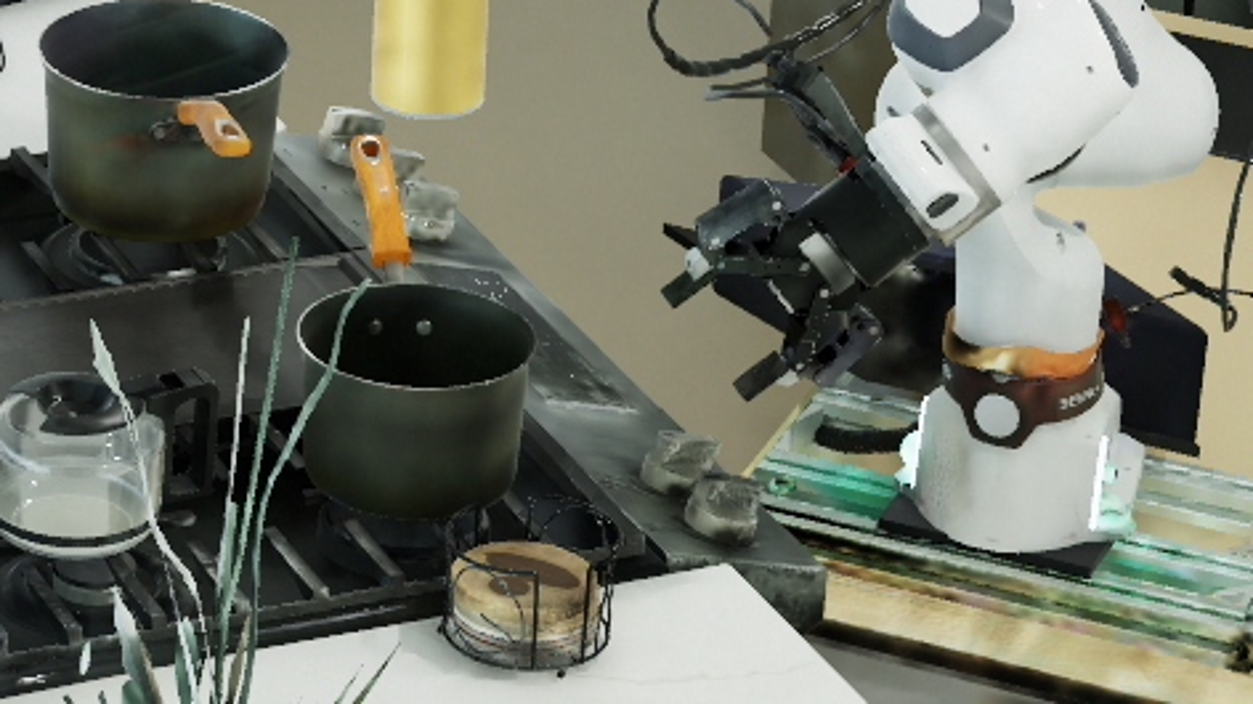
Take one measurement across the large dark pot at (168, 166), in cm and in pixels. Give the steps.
Physical size ≈ 17.3 cm
Opposite edges: (47, 119), (275, 119)
Size in pixels = 275 − 47 = 228 px
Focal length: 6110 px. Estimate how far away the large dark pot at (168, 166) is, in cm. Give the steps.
Distance from the camera = focal length × physical size / size in pixels = 6110 × 17.3 / 228 = 463.6 cm
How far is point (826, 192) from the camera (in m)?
4.08
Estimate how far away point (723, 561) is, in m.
4.29
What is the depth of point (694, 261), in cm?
407.3
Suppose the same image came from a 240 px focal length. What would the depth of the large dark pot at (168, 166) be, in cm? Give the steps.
Distance from the camera = focal length × physical size / size in pixels = 240 × 17.3 / 228 = 18.2 cm
